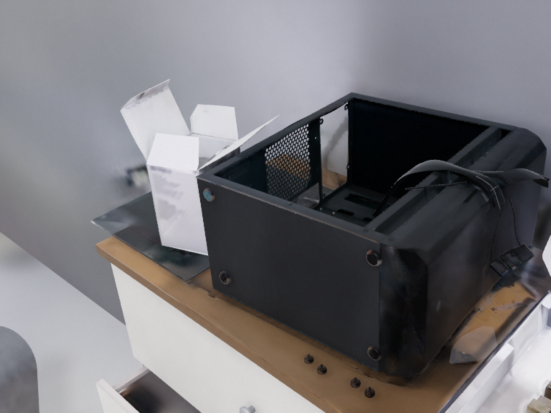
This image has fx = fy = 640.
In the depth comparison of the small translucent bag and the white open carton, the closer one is the small translucent bag.
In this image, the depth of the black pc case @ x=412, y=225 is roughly 676 mm.
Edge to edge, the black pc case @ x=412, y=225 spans 396 mm.
